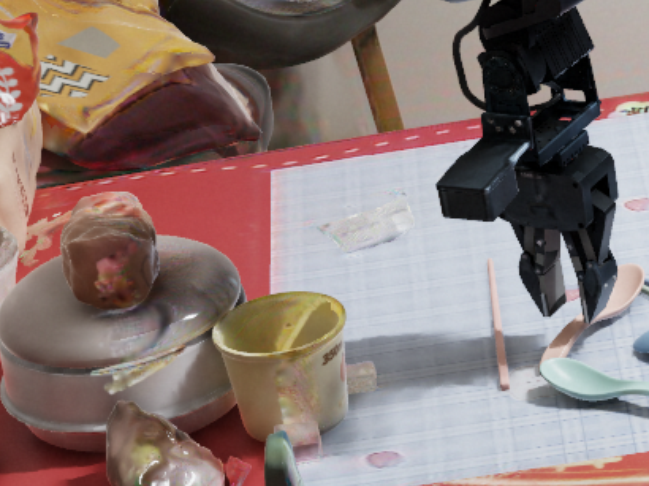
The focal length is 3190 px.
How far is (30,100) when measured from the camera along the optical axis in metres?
2.915

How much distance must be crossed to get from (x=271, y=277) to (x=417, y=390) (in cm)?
26.6

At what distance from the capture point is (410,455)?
2395 millimetres

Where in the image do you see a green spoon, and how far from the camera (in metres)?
(603, 385), 2.431 metres

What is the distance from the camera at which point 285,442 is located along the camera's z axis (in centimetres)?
231.3

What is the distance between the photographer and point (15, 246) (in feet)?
8.775

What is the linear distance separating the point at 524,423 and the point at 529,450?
42mm

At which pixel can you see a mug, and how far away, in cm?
(284,363), 240.3 cm

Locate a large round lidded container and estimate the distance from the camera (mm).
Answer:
[46, 325], 2462 mm

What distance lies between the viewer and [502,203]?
2.348m

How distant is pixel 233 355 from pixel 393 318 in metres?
0.231

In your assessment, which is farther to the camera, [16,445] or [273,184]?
[273,184]

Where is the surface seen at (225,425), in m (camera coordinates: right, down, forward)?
(-0.077, 0.142, 2.486)

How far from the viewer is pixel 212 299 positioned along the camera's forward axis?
2.471 m

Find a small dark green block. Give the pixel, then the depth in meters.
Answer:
[284,477], 2.283 meters

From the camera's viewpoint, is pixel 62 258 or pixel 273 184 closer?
pixel 62 258

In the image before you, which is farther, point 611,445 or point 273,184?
point 273,184

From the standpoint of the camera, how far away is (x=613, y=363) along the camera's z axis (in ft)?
8.112

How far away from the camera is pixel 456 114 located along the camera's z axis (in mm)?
3740

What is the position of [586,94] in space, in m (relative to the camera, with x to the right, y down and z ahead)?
(0.202, -0.115, 2.455)

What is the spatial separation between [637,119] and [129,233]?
2.019ft
